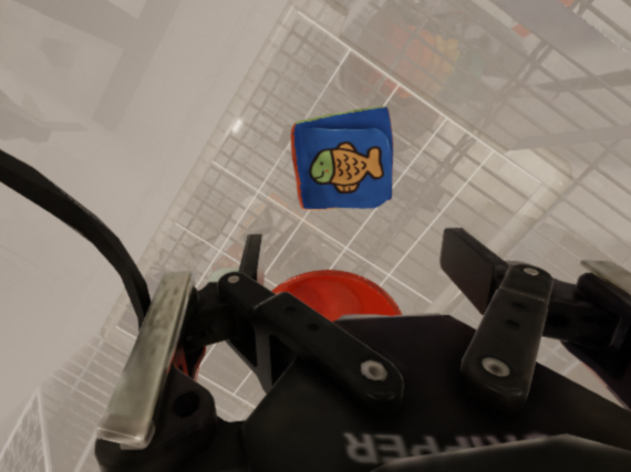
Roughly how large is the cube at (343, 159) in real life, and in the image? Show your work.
True size ~ 7.7 cm
Opposite edges: (293, 165), (392, 155)
Apparent size = sqrt((392 - 293)**2 + (165 - 155)**2) = 100 px
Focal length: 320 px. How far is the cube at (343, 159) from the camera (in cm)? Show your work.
Depth = focal length * true size / apparent size = 320 * 7.7 / 100 = 24.6 cm
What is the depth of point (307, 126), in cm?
25.6
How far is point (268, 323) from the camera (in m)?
0.09
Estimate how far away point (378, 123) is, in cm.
25.1
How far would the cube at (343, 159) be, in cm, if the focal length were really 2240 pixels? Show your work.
Depth = focal length * true size / apparent size = 2240 * 7.7 / 100 = 172.5 cm
